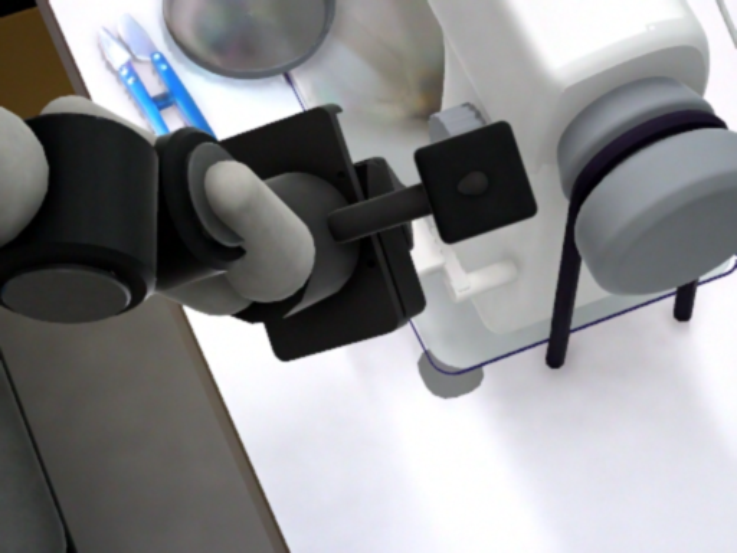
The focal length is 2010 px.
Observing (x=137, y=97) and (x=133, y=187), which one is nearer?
(x=133, y=187)

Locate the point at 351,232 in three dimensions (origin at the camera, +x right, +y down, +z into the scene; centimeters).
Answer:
(-0.7, -1.8, 83.8)

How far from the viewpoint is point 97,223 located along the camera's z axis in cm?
70.3

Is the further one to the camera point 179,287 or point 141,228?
point 179,287

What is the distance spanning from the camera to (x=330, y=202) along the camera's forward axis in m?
0.851

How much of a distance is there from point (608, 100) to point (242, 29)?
1.045 feet

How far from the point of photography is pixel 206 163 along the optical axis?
77.0 centimetres

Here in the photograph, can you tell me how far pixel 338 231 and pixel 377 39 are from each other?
33.6 cm

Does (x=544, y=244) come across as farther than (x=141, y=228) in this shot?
Yes

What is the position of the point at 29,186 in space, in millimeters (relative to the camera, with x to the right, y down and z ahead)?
(-116, -31, 691)

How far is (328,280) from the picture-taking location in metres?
0.846

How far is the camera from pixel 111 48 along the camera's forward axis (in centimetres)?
113.9

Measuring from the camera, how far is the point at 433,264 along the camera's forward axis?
38.99 inches

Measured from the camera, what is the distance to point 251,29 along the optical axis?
115.3 cm

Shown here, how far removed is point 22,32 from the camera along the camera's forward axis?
6.195ft

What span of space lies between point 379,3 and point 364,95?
0.067 meters

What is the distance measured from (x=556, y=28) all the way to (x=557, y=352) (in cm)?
20.1
